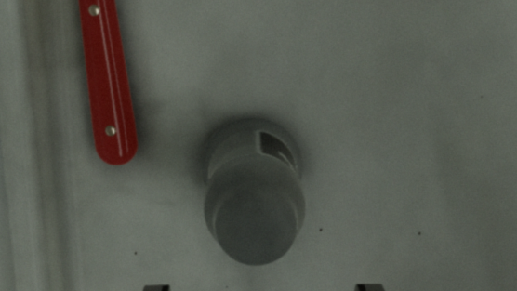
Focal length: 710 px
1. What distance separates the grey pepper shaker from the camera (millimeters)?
236
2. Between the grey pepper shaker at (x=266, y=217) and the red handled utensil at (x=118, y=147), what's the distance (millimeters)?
84
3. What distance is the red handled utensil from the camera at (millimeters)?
293
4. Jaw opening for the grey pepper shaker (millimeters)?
36
